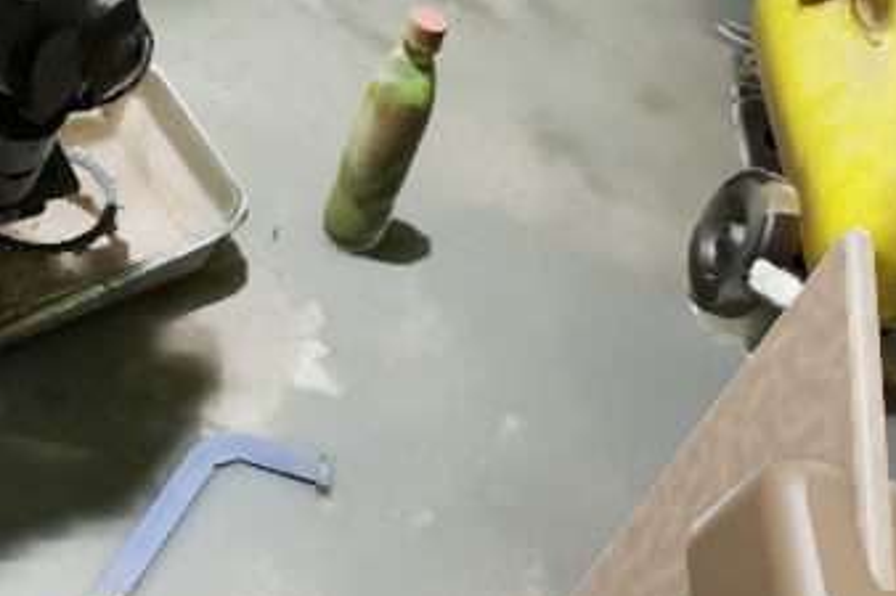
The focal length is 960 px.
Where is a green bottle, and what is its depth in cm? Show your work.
Position in the image: (398, 115)
Endpoints: (349, 132), (415, 154)
Span in the image = √((415 − 349)² + (154 − 132)²) = 70 px
Physical span ≈ 5.7 cm
Distance from the camera = focal length × physical span / span in the image = 960 × 5.7 / 70 = 78.2 cm
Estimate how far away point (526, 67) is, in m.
1.184
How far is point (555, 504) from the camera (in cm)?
80.5
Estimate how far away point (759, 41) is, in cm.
111.7
